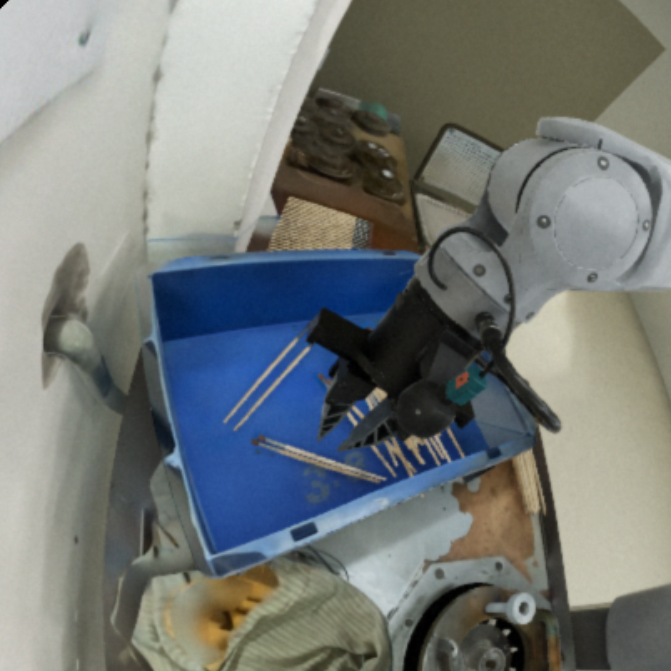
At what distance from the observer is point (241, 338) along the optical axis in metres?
0.502

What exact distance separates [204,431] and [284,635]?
23.5 centimetres

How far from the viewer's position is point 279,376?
0.489m

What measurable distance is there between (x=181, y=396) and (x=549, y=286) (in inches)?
15.63

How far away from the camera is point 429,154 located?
152.1cm

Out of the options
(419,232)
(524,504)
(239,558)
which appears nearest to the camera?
(239,558)

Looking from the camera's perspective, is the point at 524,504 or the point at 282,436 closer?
the point at 282,436

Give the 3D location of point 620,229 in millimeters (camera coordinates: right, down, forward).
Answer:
(141, -61, 153)

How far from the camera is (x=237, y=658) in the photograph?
254 millimetres

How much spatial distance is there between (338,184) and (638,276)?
31.24 inches

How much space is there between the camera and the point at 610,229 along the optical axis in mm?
154

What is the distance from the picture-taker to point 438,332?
0.217 metres

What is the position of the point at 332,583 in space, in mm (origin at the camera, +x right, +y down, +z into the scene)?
(-11, 244, 327)

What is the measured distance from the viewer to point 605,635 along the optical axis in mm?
356

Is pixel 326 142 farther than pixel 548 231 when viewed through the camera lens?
Yes

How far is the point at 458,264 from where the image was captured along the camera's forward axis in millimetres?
200

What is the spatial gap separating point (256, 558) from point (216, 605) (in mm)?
90

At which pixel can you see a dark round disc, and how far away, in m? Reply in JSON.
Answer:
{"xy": [327, 159], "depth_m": 0.896}
